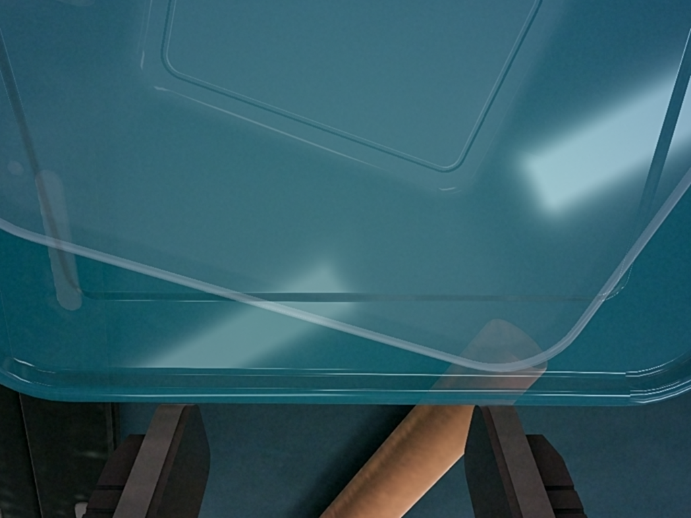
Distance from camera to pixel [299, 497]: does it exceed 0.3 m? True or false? False.
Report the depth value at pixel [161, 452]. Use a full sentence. The camera sees pixel [161, 452] at a depth of 0.087 m.
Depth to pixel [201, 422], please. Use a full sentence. The distance from the camera to pixel [201, 422] comes out to 0.101 m.
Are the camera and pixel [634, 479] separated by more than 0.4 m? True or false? False.
